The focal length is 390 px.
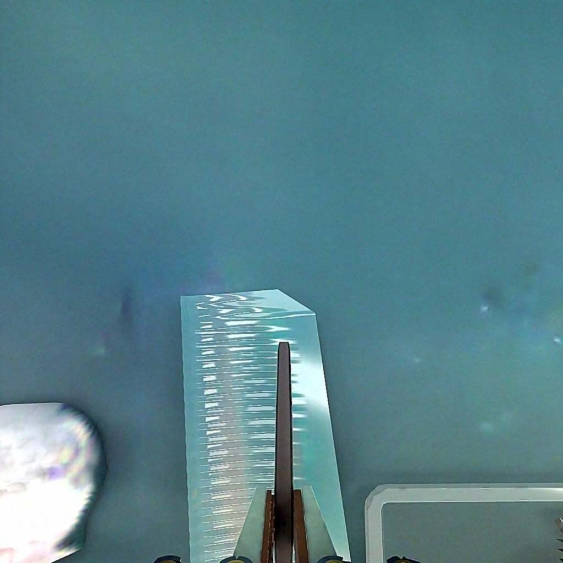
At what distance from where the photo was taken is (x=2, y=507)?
0.513 ft

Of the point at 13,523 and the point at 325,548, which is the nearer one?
the point at 325,548

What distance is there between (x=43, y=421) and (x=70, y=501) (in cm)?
3.6

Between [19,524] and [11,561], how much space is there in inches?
0.69

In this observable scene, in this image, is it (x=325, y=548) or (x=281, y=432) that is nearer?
(x=325, y=548)

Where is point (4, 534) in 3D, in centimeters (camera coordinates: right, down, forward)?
(-11.2, 10.3, 15.6)

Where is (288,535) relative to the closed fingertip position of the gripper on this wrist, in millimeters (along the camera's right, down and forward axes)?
(2, 5, -3)

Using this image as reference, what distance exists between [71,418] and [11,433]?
2.3 cm

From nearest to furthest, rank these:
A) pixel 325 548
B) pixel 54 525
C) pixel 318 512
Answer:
pixel 325 548 → pixel 318 512 → pixel 54 525

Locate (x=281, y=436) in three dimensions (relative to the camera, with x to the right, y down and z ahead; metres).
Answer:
(0.000, 0.064, 0.159)

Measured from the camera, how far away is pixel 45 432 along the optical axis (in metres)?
0.166

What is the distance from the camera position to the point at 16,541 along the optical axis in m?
0.157

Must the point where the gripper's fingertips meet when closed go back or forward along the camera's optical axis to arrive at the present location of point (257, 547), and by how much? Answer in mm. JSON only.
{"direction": "back", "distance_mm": 40}

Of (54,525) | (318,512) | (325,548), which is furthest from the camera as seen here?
(54,525)

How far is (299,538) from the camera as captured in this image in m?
0.125

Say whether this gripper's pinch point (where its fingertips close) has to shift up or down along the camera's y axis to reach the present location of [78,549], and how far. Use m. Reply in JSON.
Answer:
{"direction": "down", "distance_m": 0.024}

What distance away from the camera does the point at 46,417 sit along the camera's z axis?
171mm

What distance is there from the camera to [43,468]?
161 mm

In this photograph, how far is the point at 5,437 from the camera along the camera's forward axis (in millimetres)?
164

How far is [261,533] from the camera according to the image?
0.126m

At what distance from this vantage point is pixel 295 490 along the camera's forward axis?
6.27 inches

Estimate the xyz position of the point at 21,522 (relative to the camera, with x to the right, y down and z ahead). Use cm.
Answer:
(-10.6, 9.8, 15.8)

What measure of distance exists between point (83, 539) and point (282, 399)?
0.112m

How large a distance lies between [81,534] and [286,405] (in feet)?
0.366

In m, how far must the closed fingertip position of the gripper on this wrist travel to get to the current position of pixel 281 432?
0.034
